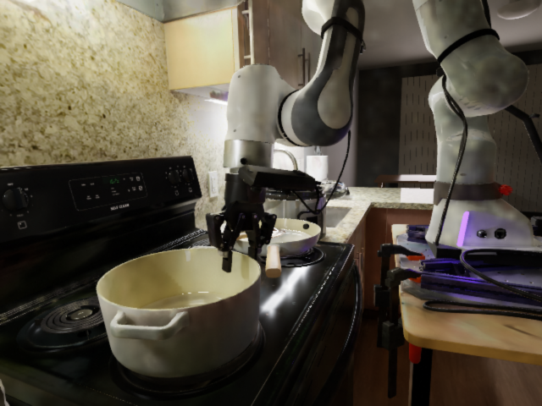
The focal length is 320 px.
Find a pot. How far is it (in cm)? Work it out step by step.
Pixel: (211, 311)
Edges: (106, 327), (259, 296)
Apparent span = √((259 − 106)² + (327 − 296)²) = 156 px
Actual span ≈ 20.3 cm
Depth = focal length × actual span ÷ apparent span = 320 × 20.3 ÷ 156 = 41.6 cm
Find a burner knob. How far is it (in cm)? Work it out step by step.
Pixel: (17, 196)
Edges: (15, 188), (15, 210)
Apparent span = 210 − 188 = 22 px
Actual span ≈ 4.3 cm
Depth = focal length × actual span ÷ apparent span = 320 × 4.3 ÷ 22 = 62.5 cm
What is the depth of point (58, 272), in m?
0.747
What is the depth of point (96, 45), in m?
0.906
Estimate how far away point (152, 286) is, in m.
0.593
